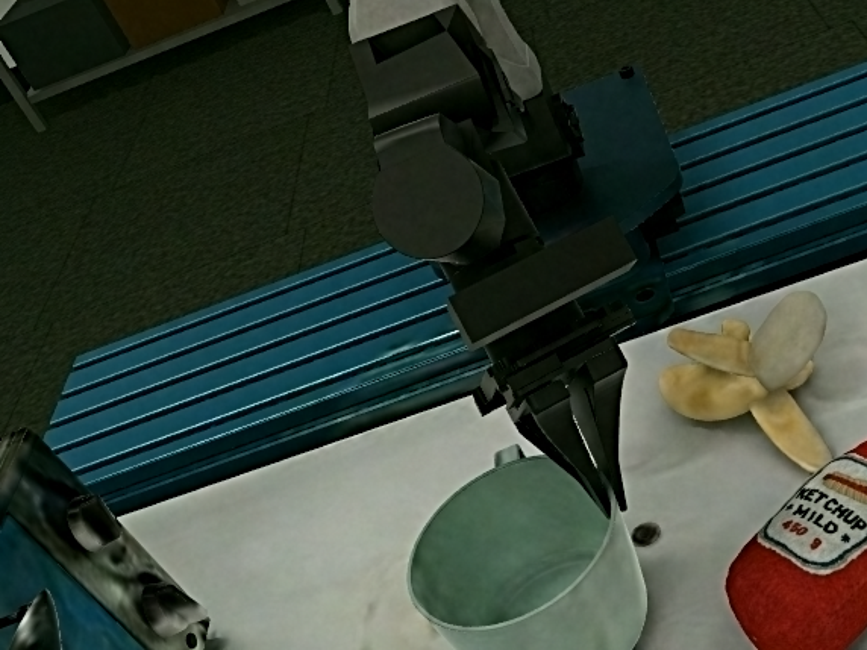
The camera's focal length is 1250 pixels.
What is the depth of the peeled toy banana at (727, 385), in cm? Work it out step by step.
True size ~ 9.7 cm
Edges: (659, 388), (803, 382)
Size in pixels = sqrt((803 - 659)**2 + (388 - 382)**2) = 144 px
Depth = focal length * true size / size in pixels = 1250 * 9.7 / 144 = 84.2 cm
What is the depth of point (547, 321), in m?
0.663
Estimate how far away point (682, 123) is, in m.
2.452
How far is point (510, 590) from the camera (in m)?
0.784
